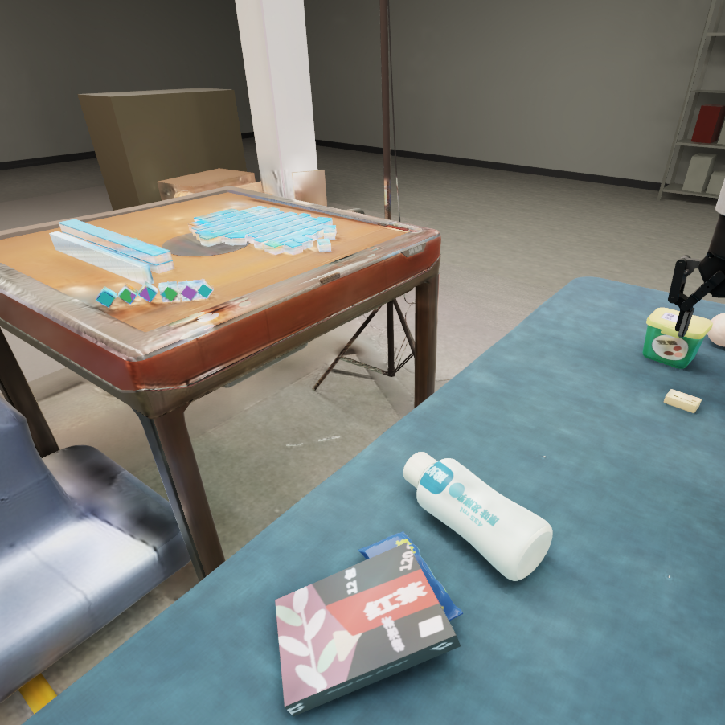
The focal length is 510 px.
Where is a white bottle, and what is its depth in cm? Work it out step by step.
Position in the image: (440, 484)
Endpoints: (420, 478), (542, 560)
Span in the image = sqrt((542 - 420)^2 + (560 - 478)^2) = 147 px
True span: about 14.5 cm
Depth = focal length * true span / span in the image = 510 * 14.5 / 147 = 50.3 cm
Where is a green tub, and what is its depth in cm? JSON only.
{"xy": [665, 354], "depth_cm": 84.0}
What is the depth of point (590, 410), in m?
0.740
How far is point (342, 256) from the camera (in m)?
1.322
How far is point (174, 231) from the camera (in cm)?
147.5
